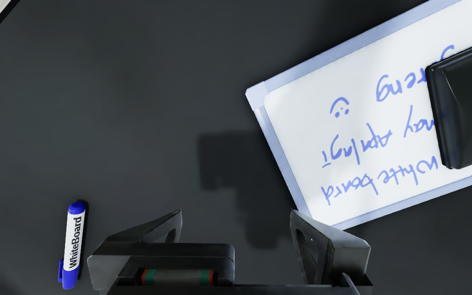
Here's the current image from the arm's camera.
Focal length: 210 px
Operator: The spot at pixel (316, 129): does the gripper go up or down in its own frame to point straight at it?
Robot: up
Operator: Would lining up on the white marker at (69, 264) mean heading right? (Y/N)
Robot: N
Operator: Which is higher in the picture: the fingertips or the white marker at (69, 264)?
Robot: the fingertips
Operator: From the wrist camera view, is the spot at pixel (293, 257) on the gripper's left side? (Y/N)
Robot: N
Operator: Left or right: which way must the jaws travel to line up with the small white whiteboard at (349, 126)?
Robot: right
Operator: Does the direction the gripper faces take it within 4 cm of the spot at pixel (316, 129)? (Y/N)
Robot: N
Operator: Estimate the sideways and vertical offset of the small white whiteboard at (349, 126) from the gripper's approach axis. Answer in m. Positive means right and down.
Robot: (0.115, -0.069)
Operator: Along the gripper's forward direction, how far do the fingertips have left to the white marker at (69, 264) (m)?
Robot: 0.061
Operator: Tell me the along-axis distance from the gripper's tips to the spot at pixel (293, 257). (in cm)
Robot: 7.2
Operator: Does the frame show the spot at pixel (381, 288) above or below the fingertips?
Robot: below
